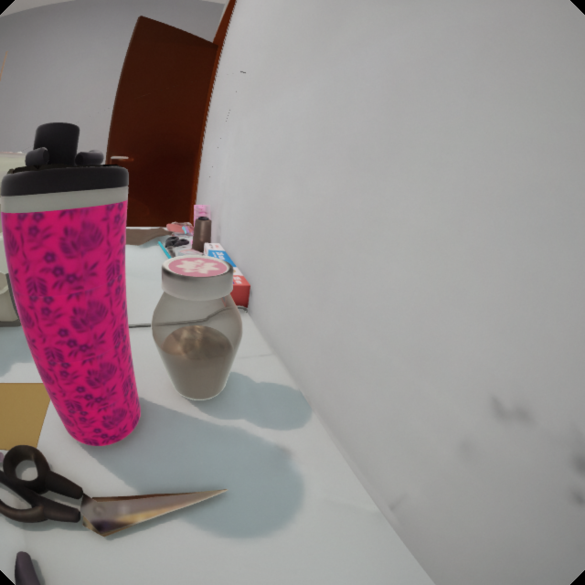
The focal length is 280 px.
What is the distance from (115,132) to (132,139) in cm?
13.8

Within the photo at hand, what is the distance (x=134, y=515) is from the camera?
13.8 centimetres

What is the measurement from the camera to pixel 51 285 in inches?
4.89

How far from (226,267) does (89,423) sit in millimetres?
195

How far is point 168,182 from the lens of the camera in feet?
5.735

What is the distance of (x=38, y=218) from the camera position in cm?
10.6

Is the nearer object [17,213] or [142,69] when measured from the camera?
[17,213]

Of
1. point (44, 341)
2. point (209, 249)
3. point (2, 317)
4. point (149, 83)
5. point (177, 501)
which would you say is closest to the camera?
point (44, 341)

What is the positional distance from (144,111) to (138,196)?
57.7cm

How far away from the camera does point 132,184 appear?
59.91 inches

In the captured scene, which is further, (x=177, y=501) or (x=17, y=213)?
(x=177, y=501)

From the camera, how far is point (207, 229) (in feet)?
2.377

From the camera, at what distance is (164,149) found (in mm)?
1604

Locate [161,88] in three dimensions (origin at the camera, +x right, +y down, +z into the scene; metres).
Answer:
(-0.875, -1.363, 1.357)

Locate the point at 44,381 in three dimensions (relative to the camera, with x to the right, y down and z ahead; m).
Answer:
(-0.199, 0.072, 0.152)

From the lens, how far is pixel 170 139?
1.608 metres

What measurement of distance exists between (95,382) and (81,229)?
11.5cm
